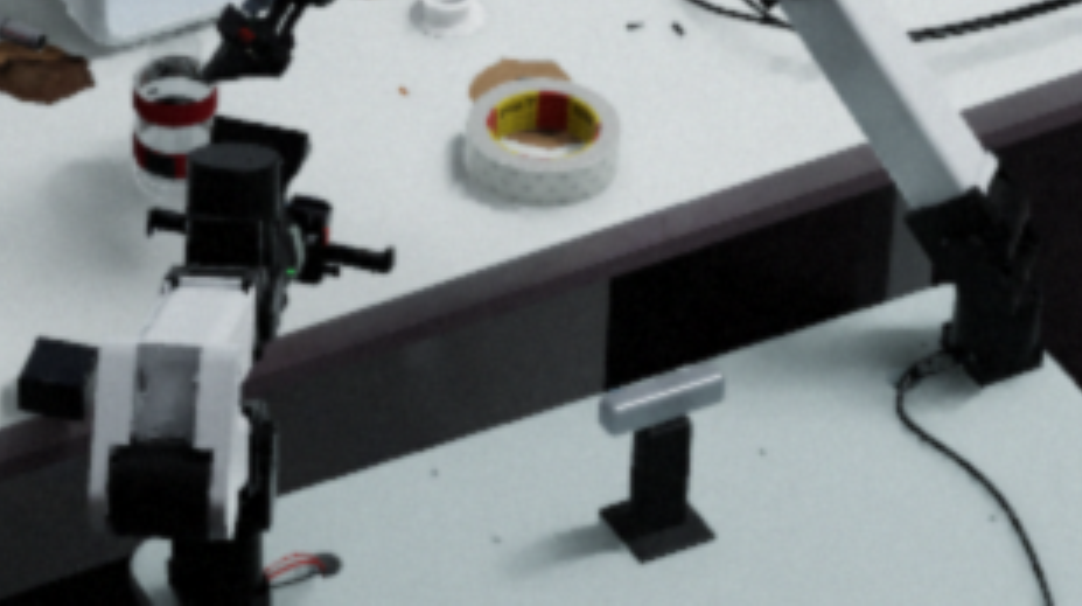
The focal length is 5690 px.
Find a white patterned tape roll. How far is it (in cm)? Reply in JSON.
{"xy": [488, 113], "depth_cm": 420.1}
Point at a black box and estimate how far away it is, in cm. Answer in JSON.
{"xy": [71, 380], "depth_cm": 394.9}
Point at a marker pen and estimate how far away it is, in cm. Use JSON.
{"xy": [15, 36], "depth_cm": 430.2}
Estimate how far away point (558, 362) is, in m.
5.122
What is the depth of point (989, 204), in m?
3.929
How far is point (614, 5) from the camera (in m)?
4.374
